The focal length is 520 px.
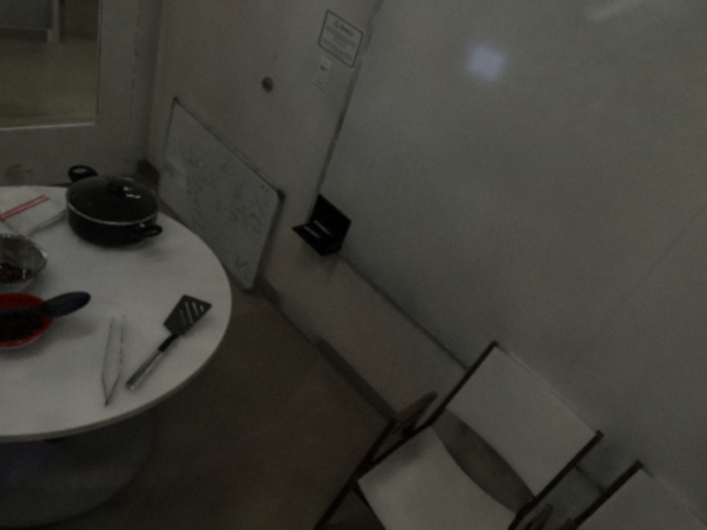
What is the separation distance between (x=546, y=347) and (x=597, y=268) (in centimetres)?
33.4

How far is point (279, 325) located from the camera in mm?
2613

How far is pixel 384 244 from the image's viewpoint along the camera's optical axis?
206.4 centimetres

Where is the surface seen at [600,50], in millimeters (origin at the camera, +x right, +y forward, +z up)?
(663, 1354, 575)

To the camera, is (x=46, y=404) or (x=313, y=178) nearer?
(x=46, y=404)

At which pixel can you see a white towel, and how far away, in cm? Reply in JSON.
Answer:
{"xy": [38, 207], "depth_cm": 161.4}

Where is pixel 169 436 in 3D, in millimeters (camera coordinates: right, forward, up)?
(-678, 2007, -637)

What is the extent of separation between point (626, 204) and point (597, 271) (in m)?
0.220

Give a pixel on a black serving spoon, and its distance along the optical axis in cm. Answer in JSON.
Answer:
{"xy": [68, 302], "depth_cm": 131.9}

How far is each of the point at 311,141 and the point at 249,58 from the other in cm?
49.1

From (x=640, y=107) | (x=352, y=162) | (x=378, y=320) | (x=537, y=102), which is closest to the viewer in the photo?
(x=640, y=107)

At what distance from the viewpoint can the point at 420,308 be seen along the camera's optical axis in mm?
2025

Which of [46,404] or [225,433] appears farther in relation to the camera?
[225,433]

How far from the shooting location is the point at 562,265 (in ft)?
5.191

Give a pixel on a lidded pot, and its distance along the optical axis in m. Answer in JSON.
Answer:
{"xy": [117, 209], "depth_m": 1.565}

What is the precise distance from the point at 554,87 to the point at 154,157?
2.382 meters

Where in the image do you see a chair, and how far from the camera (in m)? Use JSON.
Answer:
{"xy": [437, 490], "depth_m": 1.733}

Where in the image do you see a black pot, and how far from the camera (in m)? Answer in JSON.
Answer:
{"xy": [128, 236], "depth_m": 1.585}

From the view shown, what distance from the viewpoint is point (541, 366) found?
172.4 cm

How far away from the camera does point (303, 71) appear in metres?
2.131

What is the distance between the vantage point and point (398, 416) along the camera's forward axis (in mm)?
1593

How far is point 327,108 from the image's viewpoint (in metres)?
2.097

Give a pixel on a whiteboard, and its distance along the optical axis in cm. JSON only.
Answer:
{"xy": [224, 211], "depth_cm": 272.9}
